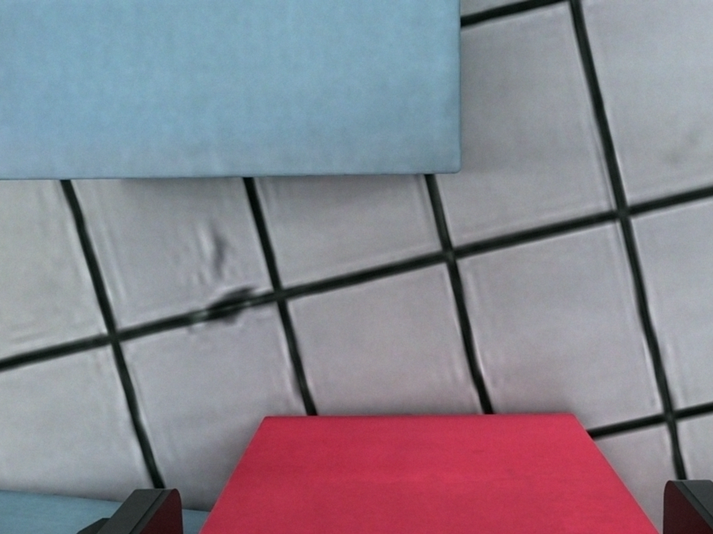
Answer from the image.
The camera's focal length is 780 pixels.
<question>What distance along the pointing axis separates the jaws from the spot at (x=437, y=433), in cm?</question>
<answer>2.0</answer>
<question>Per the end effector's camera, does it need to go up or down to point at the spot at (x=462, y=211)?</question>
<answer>up</answer>
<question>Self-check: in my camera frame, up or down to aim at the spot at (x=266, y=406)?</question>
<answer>up</answer>
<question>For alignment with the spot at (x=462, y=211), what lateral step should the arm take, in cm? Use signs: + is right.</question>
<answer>0.9</answer>
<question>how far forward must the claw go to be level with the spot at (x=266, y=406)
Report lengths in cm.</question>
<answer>3.2</answer>
